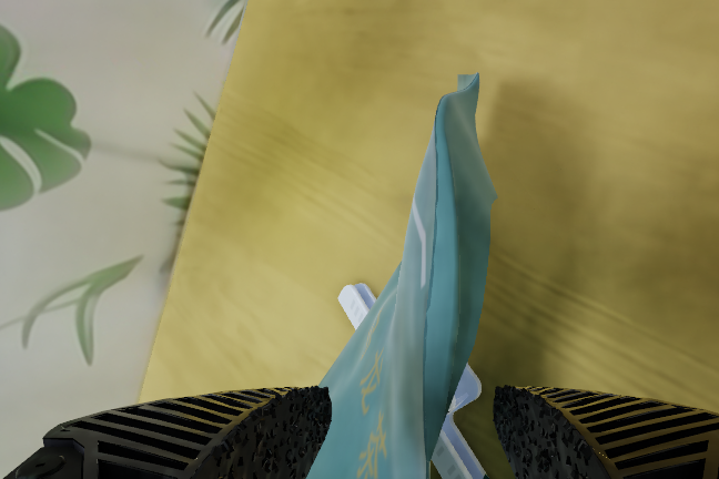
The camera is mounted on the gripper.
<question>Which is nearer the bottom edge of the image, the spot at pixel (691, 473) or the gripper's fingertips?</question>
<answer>the spot at pixel (691, 473)</answer>
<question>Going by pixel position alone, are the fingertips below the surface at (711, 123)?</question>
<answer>yes</answer>
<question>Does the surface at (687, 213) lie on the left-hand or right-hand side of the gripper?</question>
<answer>right</answer>
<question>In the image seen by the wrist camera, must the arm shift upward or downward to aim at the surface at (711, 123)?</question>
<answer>up</answer>
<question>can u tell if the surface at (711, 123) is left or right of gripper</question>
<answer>right</answer>
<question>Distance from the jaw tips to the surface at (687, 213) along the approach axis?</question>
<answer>approx. 3.5in</answer>
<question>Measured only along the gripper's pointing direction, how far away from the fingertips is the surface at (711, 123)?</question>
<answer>approx. 3.6in</answer>
